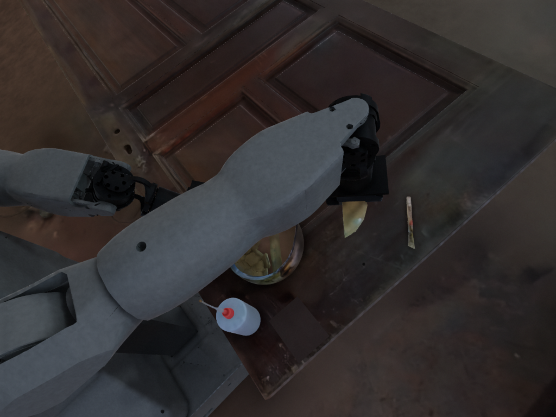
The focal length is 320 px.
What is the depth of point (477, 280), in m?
1.21
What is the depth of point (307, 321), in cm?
57.0
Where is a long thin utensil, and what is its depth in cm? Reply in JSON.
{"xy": [409, 215], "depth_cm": 60.6}
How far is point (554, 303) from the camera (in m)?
1.13
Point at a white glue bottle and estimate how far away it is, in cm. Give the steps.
Location: (248, 322)
Edge pixels: (231, 332), (245, 303)
Size in pixels = √((245 - 231)² + (332 - 303)²) = 32 px
Actual size ≈ 5.1 cm
Depth = focal length × actual size / size in pixels = 320 × 5.1 / 32 = 51.0 cm
